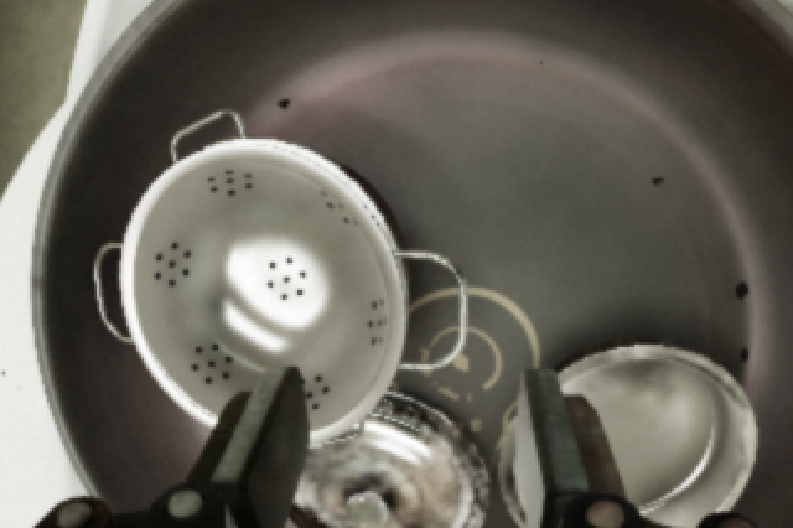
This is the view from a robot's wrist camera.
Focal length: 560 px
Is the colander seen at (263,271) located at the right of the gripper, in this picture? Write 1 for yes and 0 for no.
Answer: 0
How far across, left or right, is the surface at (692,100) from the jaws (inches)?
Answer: right by 3.5 in
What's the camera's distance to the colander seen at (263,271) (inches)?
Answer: about 7.8 in
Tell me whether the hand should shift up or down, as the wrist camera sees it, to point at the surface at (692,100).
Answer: up
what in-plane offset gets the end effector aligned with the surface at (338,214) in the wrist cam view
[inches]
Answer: left by 1.1 in, up by 0.7 in
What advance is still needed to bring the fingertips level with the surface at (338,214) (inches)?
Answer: about 2.9 in
